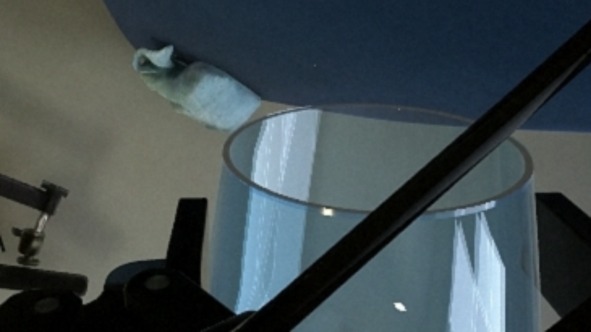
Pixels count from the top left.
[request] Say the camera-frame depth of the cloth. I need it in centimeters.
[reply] 71.2 centimeters.
